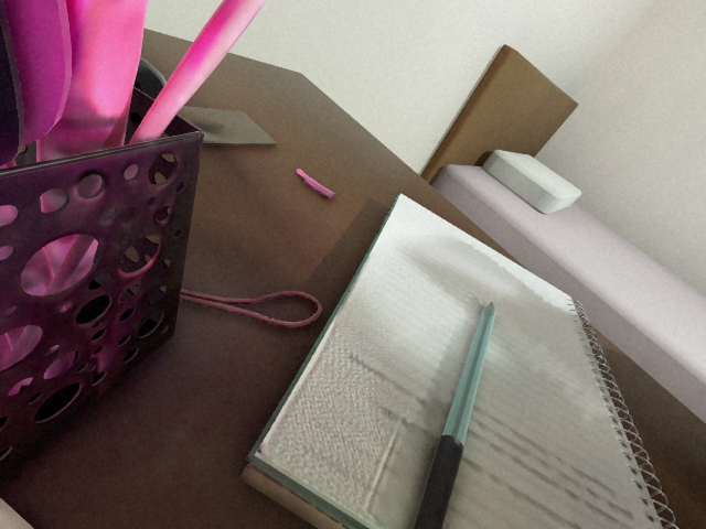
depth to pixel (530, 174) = 162 cm
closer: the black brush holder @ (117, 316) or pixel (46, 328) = Pixel (46, 328)
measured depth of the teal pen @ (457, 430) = 14 cm
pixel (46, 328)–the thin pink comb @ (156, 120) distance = 6 cm
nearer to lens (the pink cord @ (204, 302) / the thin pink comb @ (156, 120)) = The thin pink comb
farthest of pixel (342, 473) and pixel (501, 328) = Pixel (501, 328)
